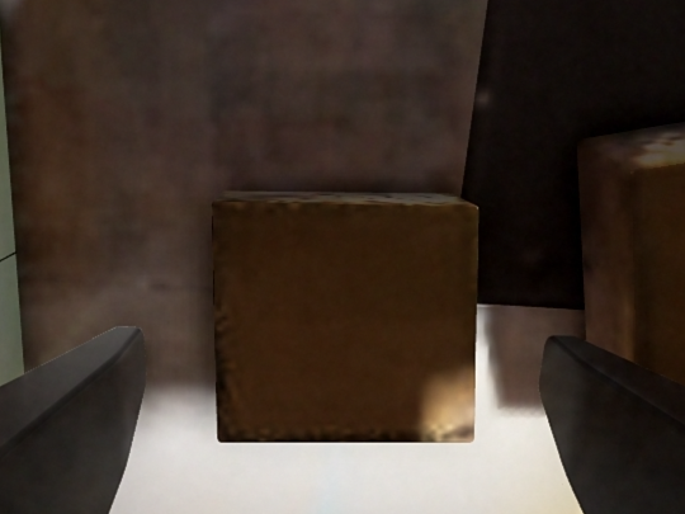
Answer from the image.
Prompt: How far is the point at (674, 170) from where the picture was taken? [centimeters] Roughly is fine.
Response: ~11 cm

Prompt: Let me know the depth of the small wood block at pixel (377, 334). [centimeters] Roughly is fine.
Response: ~12 cm

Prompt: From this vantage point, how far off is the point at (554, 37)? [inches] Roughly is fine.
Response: ~5 in

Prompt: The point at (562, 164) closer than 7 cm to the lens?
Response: no

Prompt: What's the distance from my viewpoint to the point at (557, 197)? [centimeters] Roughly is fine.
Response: ~13 cm

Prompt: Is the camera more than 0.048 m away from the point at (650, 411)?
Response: yes

